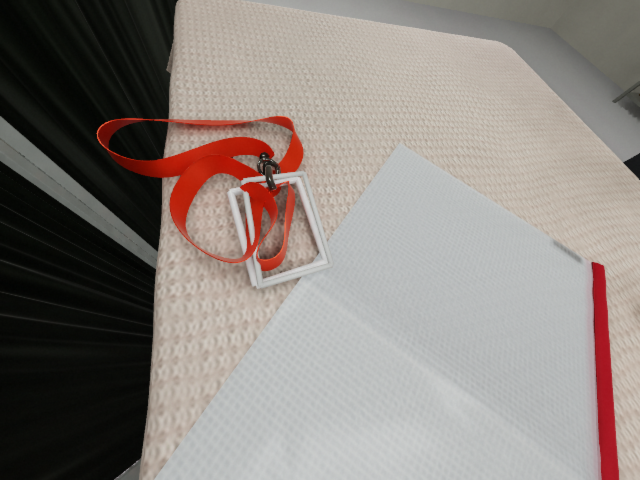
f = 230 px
Operator: The spot at pixel (280, 108) closer than 0.53 meters to the lens?
Robot: yes
Operator: The orange lanyard at (186, 165) closer than 0.072 meters to the lens?
Robot: no
Operator: The spot at pixel (537, 184) closer than 0.1 meters to the lens?
Robot: no
Operator: The spot at pixel (242, 88) closer than 0.14 meters to the lens?
Robot: no
Operator: The spot at pixel (620, 185) closer than 0.5 meters to the lens?
Robot: yes
Operator: camera to the spot at pixel (320, 139) distance pls
[m]
Robot: 0.225
Operator: Between the orange lanyard at (186, 165) and the spot at pixel (242, 88), what's the distance, in m?
Robot: 0.116
